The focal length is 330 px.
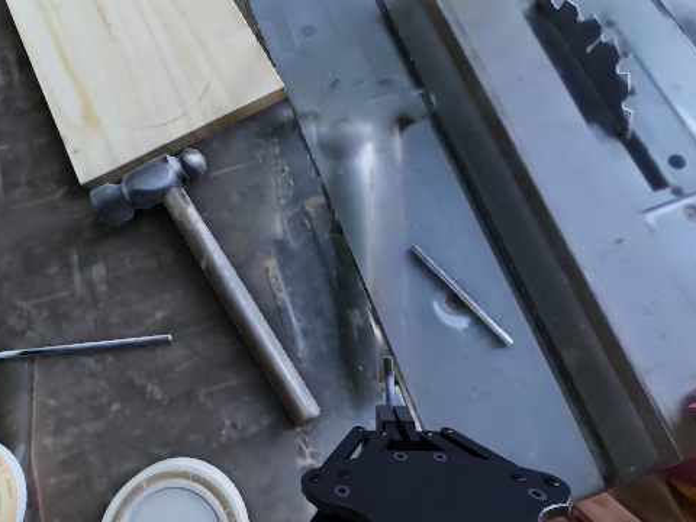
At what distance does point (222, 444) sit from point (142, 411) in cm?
7.2

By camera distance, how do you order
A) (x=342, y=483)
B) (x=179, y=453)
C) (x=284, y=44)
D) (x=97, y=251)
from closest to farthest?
(x=342, y=483) → (x=179, y=453) → (x=97, y=251) → (x=284, y=44)

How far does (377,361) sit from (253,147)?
0.227 metres

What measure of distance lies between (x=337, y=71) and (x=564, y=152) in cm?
22.6

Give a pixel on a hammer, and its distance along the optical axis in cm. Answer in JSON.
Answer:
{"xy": [150, 181], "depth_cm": 25.9}

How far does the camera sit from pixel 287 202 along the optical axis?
30.0cm

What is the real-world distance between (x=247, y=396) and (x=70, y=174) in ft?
0.887

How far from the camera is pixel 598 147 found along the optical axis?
335 millimetres

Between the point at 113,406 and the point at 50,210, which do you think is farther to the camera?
the point at 50,210

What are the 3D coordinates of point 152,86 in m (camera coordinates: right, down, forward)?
(-0.189, -0.169, 0.294)

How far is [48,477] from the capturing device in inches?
9.18

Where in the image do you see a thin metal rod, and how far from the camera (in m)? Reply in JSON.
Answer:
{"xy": [424, 257], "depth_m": 0.291}

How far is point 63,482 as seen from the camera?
0.767ft

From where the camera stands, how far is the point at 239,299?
25.9 cm

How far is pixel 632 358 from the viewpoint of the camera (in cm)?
29.5

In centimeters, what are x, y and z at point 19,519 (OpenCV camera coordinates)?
(-25.3, 19.9, 22.2)

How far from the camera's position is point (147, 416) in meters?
0.250

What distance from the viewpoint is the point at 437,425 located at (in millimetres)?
269

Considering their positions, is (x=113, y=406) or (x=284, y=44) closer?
(x=113, y=406)
